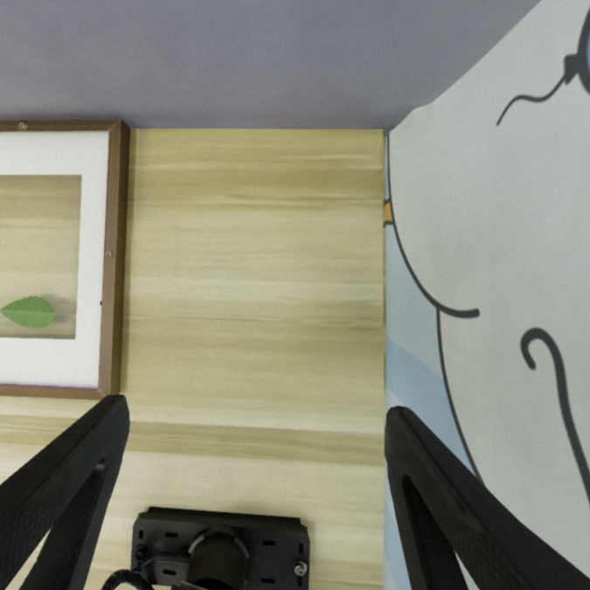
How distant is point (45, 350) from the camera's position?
363 millimetres

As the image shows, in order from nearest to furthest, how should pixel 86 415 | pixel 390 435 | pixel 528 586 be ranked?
pixel 528 586, pixel 86 415, pixel 390 435

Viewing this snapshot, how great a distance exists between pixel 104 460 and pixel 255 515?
40.5 centimetres

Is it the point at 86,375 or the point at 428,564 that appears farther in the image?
the point at 86,375

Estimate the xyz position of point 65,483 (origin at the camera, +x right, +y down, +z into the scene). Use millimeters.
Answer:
(-47, 36, 66)

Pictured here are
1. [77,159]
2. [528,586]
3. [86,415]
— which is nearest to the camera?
[528,586]

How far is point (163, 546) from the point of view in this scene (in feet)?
1.325

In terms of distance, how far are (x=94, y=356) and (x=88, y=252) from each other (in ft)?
0.403

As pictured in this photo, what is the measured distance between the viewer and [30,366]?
0.364m

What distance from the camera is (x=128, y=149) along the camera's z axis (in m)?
0.362

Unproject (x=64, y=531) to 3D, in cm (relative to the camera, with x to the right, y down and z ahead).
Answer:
(-5.4, 5.2, 7.8)

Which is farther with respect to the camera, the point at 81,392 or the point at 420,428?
the point at 81,392

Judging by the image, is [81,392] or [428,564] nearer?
[428,564]

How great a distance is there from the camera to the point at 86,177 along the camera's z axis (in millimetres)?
342

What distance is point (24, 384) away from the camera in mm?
362

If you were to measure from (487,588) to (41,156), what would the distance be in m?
0.486

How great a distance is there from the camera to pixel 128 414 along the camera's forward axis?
9.6cm

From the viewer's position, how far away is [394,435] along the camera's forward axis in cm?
9.9

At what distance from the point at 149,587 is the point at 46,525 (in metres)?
0.442

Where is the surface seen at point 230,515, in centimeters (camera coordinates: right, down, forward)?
(-8.7, 24.6, 42.6)

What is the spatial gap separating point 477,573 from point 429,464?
0.017 meters

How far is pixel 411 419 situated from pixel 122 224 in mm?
383

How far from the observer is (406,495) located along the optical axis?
0.307ft
